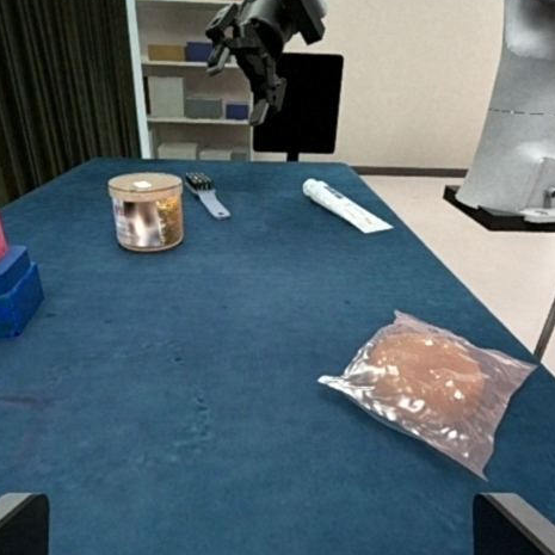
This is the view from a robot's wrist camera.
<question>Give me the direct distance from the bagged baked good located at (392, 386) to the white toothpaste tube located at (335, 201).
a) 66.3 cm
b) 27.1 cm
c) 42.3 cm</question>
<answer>c)</answer>
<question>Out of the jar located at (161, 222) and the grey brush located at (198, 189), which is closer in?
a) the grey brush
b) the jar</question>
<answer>b)</answer>
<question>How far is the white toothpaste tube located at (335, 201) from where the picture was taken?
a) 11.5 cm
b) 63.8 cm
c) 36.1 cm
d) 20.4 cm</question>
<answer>b)</answer>
